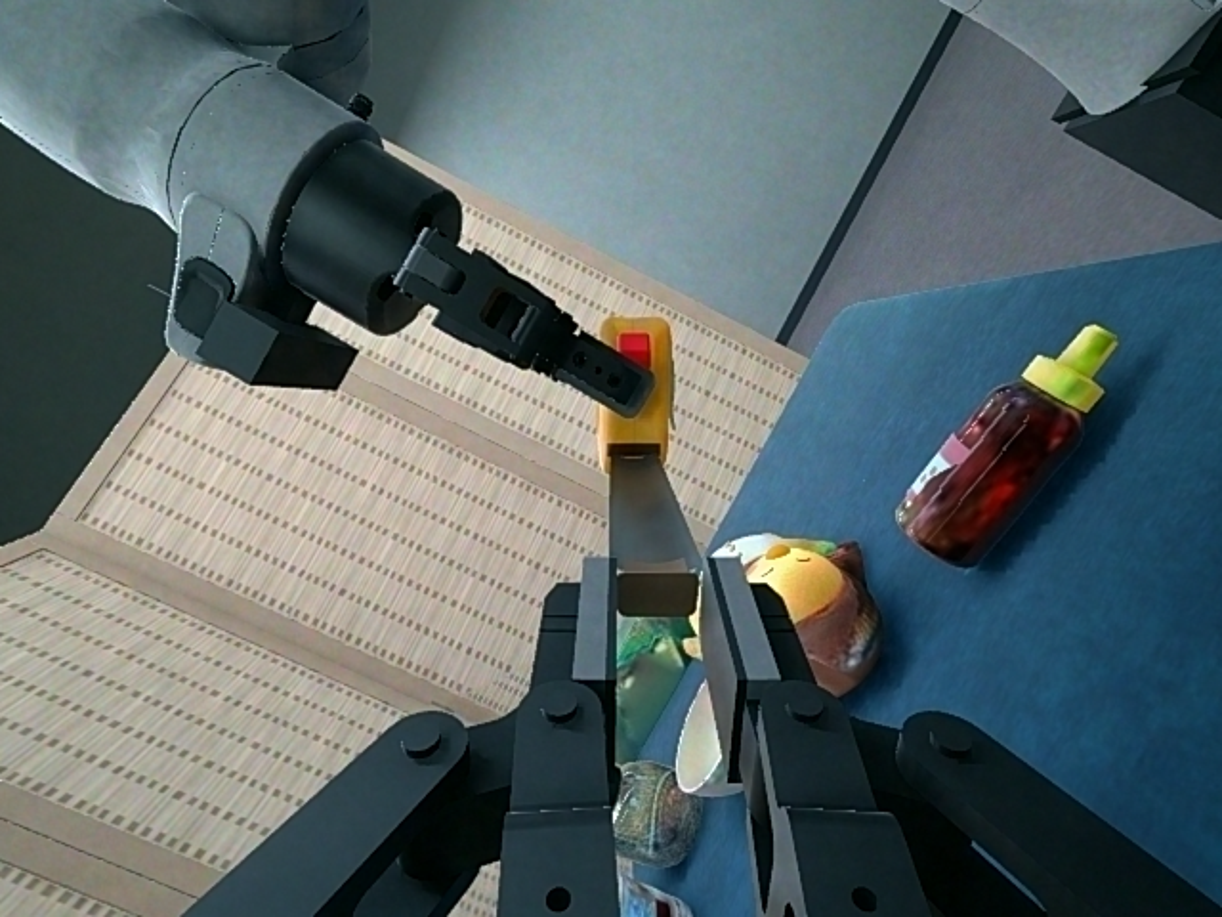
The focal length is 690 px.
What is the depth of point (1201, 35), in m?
0.484
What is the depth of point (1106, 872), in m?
0.076
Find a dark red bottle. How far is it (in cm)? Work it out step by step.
Pixel: (959, 499)
Opposite edges: (923, 550), (1052, 395)
Span in pixels = sqrt((1052 - 923)^2 + (550 - 395)^2) = 202 px
Physical span ≈ 11.7 cm
Distance = focal length * physical span / span in pixels = 690 * 11.7 / 202 = 40.0 cm
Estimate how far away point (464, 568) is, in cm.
126.0
